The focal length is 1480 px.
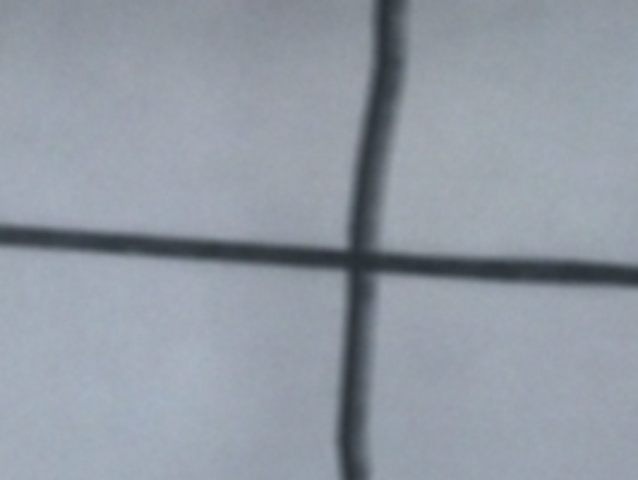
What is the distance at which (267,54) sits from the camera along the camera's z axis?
0.152 metres

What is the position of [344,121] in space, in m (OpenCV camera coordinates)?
(0.003, -0.012, 0.154)

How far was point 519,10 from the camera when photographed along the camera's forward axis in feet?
0.484

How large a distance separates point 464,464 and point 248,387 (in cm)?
2.6

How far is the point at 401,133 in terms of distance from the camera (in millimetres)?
153

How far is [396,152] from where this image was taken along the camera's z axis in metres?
0.154

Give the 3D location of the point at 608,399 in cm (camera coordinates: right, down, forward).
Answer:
(3.2, 1.8, 16.2)

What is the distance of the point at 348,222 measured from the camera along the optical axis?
0.157 metres

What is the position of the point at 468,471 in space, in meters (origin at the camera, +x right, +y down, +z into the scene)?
(0.017, 0.026, 0.166)

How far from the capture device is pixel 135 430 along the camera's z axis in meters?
0.168

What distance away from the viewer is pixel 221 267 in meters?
0.160

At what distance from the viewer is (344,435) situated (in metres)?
0.166

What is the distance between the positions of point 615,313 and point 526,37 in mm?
32

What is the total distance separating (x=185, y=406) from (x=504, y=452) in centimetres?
3.6

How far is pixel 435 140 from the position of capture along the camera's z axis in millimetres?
153

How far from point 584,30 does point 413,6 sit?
0.057 feet
